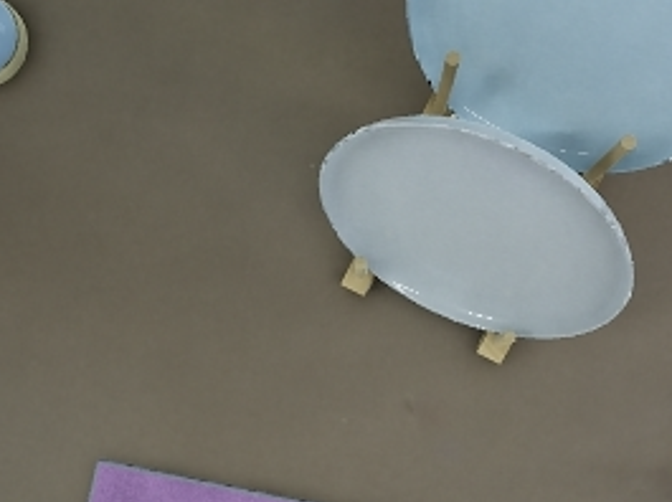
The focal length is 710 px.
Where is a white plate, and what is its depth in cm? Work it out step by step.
Position in the image: (432, 186)
Edge pixels: (329, 151), (628, 301)
Span in pixels = √((628 - 329)² + (301 - 151)²) = 335 px
Physical span ≈ 18.3 cm
Distance from the camera = focal length · physical span / span in pixels = 710 · 18.3 / 335 = 38.8 cm
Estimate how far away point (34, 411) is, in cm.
50.9
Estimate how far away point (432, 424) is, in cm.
50.0
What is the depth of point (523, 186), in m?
0.360
